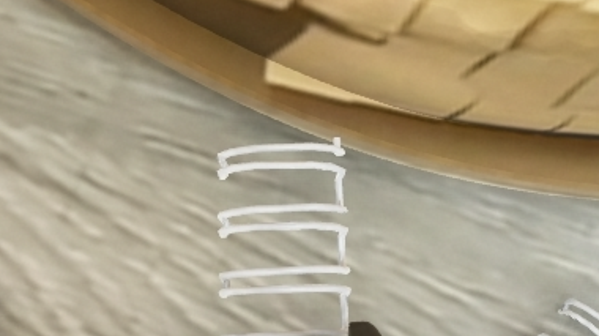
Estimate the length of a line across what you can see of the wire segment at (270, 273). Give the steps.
Actual span ≈ 1.8 cm
Edges: (219, 275), (349, 270)
Apparent span = √((349 - 219)² + (275 - 270)²) = 130 px
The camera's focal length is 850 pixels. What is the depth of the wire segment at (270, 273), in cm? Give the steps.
Distance = focal length · actual span / apparent span = 850 · 1.8 / 130 = 11.8 cm
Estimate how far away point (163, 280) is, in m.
0.159
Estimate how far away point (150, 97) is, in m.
0.166
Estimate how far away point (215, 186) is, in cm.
16.3
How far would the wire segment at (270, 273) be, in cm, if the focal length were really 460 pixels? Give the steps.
Distance = focal length · actual span / apparent span = 460 · 1.8 / 130 = 6.4 cm
